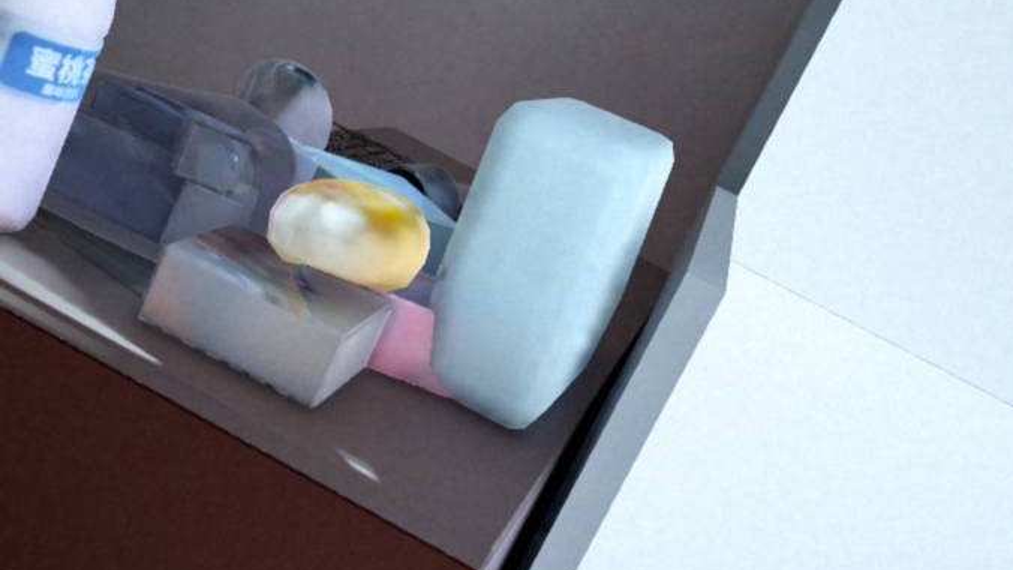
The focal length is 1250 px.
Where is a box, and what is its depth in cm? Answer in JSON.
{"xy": [267, 317], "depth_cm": 74.2}
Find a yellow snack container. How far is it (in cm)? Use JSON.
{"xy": [337, 237], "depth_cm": 70.8}
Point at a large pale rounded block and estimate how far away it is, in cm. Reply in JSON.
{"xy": [502, 314], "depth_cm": 84.0}
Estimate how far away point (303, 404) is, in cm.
75.1
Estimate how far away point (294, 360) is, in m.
0.744
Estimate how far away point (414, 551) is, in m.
0.704
